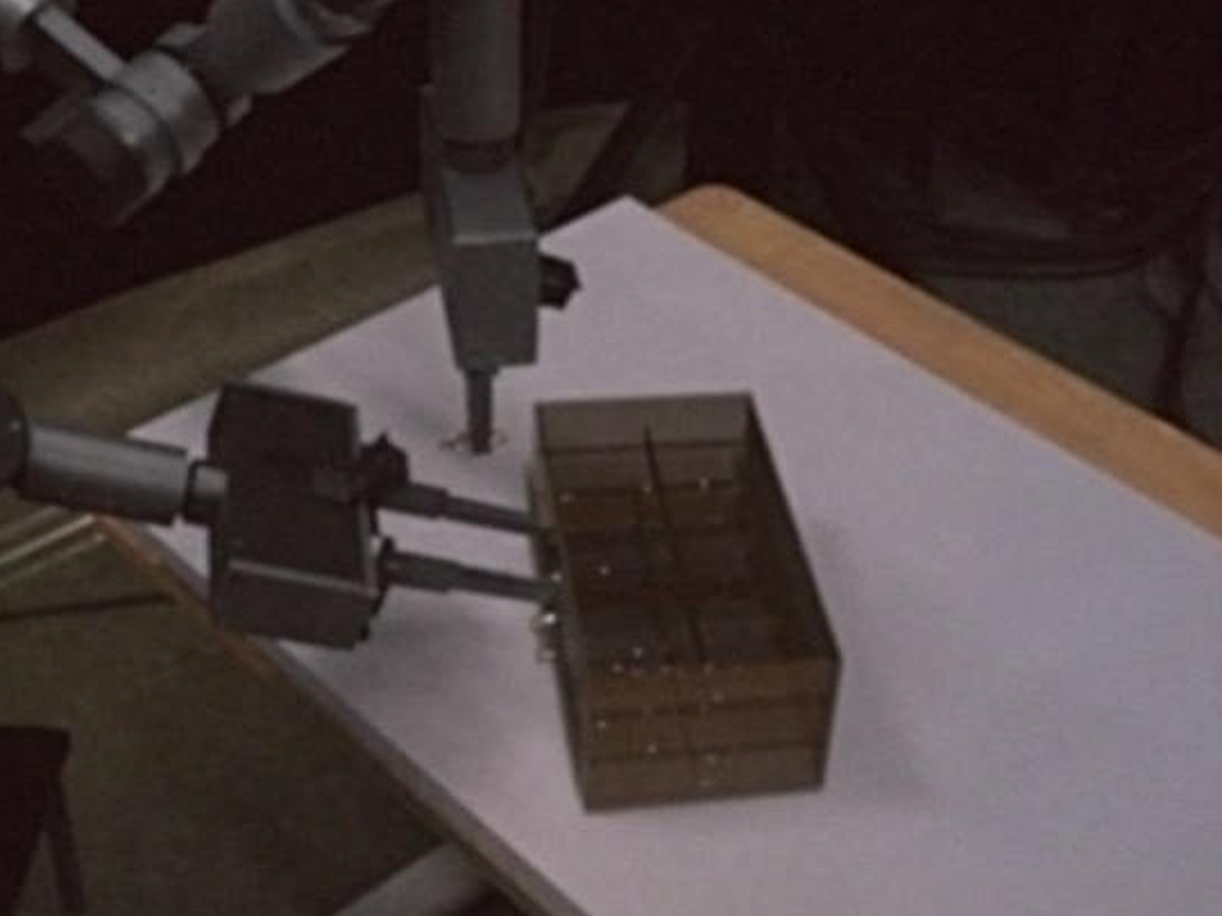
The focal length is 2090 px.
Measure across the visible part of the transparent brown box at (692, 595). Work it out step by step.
Physical span ≈ 16.2 cm
Endpoints: (537, 610), (818, 583)
Span in pixels = √((818 - 537)² + (610 - 583)²) = 282 px
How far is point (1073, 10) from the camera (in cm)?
259.8
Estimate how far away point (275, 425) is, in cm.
113.7
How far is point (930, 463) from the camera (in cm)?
136.2
